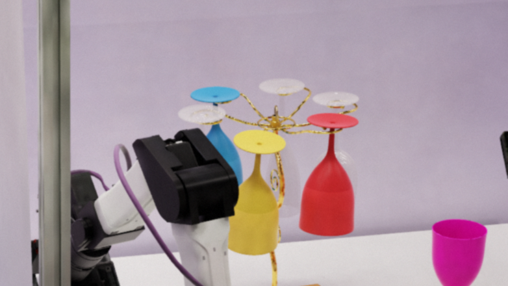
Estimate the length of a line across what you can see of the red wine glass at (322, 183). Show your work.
Actual size: about 6.9 cm
Endpoints: (305, 183), (351, 185)
Size in the image = sqrt((351 - 305)^2 + (185 - 183)^2) = 46 px
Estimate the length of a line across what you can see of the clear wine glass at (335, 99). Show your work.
Actual size: about 7.0 cm
Endpoints: (312, 99), (359, 99)
Size in the image = 359 - 312 = 47 px
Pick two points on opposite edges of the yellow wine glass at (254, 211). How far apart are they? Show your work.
Actual size: about 18.3 cm
Endpoints: (252, 255), (260, 130)
Size in the image = sqrt((260 - 252)^2 + (255 - 130)^2) = 125 px
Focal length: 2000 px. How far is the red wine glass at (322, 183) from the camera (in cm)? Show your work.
Depth = focal length * actual size / size in the image = 2000 * 6.9 / 46 = 300.0 cm
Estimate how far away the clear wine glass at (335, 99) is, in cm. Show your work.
Depth = focal length * actual size / size in the image = 2000 * 7.0 / 47 = 297.9 cm
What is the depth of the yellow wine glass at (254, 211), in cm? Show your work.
Depth = focal length * actual size / size in the image = 2000 * 18.3 / 125 = 292.8 cm
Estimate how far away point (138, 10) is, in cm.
318.6
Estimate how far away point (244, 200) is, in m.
2.912
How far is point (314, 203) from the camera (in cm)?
295.0
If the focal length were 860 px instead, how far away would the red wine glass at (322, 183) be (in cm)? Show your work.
Depth = focal length * actual size / size in the image = 860 * 6.9 / 46 = 129.0 cm
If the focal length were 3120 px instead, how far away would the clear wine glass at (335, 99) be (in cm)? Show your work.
Depth = focal length * actual size / size in the image = 3120 * 7.0 / 47 = 464.7 cm
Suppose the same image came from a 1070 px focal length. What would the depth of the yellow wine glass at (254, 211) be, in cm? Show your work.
Depth = focal length * actual size / size in the image = 1070 * 18.3 / 125 = 156.6 cm
